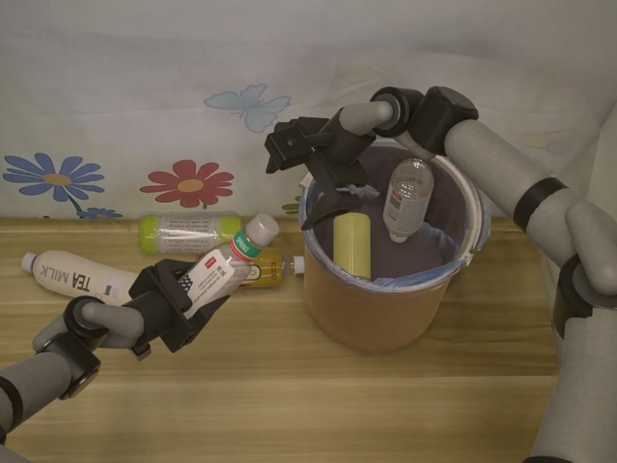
is the surface at x=312, y=462 nearer to camera compared to the surface at x=101, y=35
Answer in JSON.
Answer:
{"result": false}
The brown trash can at x=359, y=314 farther than the surface at x=76, y=41 by (feet)? Answer in JSON.
Answer:
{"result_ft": 0.7}
Distance, the surface at x=187, y=333 to the surface at x=101, y=35 (feet)? Answer in JSON.
Answer:
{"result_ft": 1.3}
Which lies at the greater depth: the surface at x=218, y=329 or the surface at x=369, y=59? Answer in JSON.
Answer:
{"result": "surface at x=218, y=329"}
Quick one: depth of the surface at x=187, y=333 (feet)? Answer in JSON.
Answer:
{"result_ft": 4.0}
How much distance separates the camera from the surface at x=96, y=91 (feet)? Answer in JSON.
Answer:
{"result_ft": 4.4}
